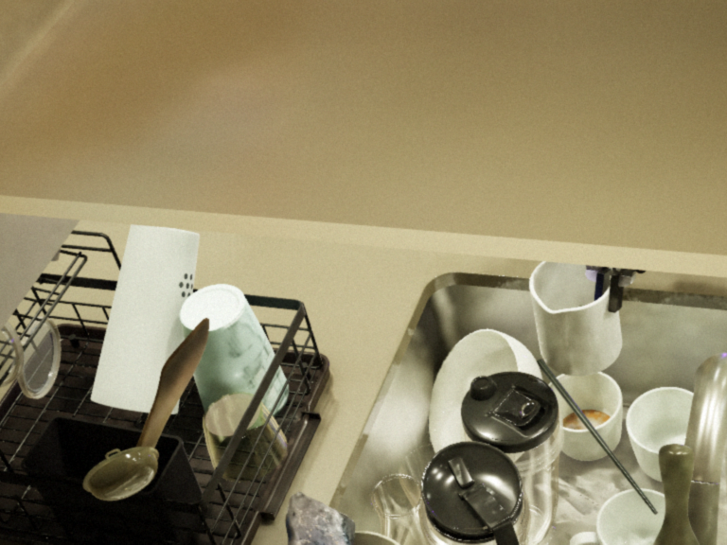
The surface at 189,510 and the surface at 588,397: which of them is farther from the lens? Answer in a sentence.
Answer: The surface at 588,397 is deeper.
The surface at 181,470 and the surface at 398,423: which of them is farther from the lens? Answer in a sentence.
Answer: The surface at 398,423 is deeper.
The surface at 339,274 and the surface at 56,433: which of them is farther from the lens? Answer in a sentence.
Answer: The surface at 339,274 is deeper.
Give me the depth of the surface at 348,335. Answer in a sentence.
Answer: It's roughly 145 centimeters from the lens.
Say how far the surface at 56,433 is from the surface at 181,470. Tell me briefly.
Answer: 14 centimeters or so.
